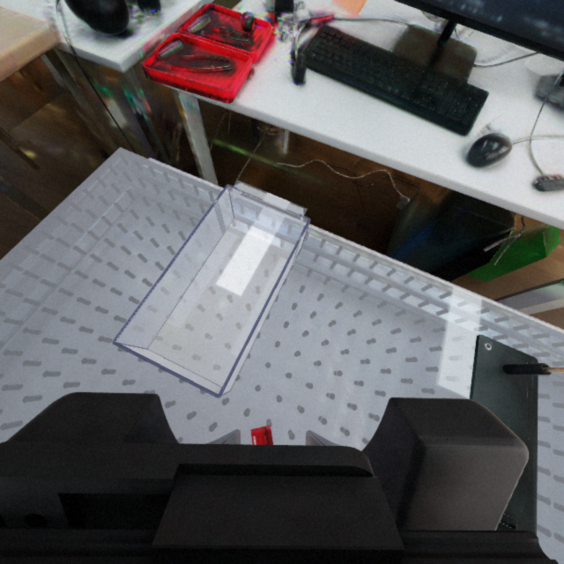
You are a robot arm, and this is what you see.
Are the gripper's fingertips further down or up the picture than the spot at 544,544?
up
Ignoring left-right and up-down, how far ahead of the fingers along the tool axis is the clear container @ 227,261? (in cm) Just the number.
18.0
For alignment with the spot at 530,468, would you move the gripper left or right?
right
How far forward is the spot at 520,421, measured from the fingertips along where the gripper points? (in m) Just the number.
0.082
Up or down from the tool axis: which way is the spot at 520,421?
down
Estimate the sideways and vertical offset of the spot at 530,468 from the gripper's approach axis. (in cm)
right 25.3 and down 11.4
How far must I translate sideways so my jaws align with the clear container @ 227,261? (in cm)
left 6.1
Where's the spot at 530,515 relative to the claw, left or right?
right
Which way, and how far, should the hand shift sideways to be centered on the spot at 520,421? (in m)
right 0.258
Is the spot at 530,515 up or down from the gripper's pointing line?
down
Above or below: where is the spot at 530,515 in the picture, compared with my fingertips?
below
